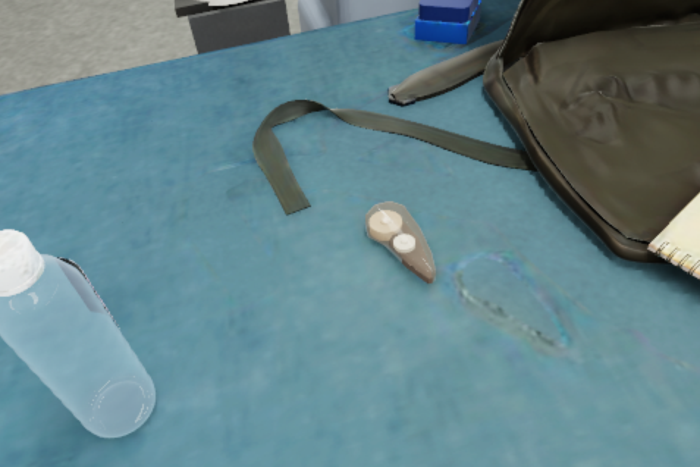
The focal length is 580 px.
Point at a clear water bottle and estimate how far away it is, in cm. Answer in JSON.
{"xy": [66, 338], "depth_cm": 31.4}
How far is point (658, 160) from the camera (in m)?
0.479
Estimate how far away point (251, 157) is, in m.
0.588
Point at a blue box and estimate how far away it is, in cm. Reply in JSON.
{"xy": [440, 11], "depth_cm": 66.4}
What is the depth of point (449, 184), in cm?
52.7
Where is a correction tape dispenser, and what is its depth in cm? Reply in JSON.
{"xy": [383, 219], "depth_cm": 48.6}
